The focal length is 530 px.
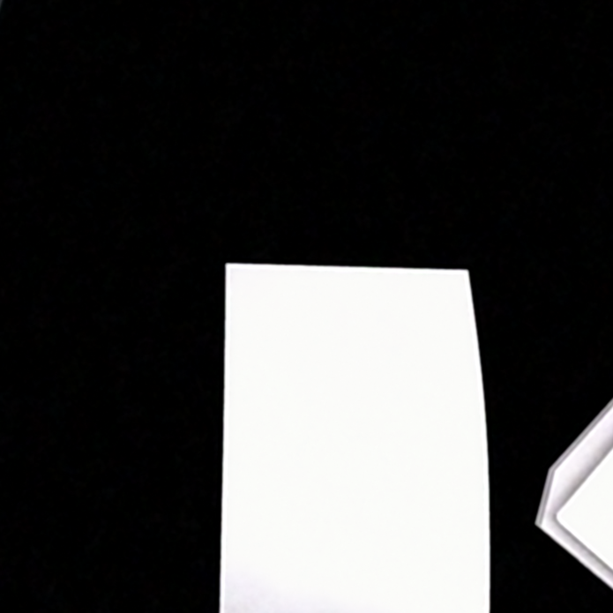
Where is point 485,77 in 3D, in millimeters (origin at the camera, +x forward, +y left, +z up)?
(155, -51, 65)

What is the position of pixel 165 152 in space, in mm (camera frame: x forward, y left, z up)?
(155, 39, 43)

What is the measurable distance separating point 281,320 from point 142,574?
0.075 metres

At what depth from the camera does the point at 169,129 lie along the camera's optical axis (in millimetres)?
156

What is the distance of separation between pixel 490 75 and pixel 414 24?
27 millimetres

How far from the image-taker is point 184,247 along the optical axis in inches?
5.85

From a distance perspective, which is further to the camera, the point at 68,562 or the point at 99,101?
the point at 99,101

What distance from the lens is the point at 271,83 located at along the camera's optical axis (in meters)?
0.158

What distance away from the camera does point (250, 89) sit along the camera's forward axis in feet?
0.518

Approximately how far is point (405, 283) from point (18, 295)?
0.105m

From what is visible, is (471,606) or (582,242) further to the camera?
(582,242)

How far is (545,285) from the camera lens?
14.2 cm

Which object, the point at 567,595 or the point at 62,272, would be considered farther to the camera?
the point at 62,272

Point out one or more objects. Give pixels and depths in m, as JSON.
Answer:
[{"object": "white bookmark", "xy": [321, 434], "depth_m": 0.134}]

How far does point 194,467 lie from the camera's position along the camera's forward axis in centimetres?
13.5

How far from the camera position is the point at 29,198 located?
154 mm

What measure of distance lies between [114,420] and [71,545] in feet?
0.111

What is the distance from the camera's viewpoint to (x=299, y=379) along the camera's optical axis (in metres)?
0.137
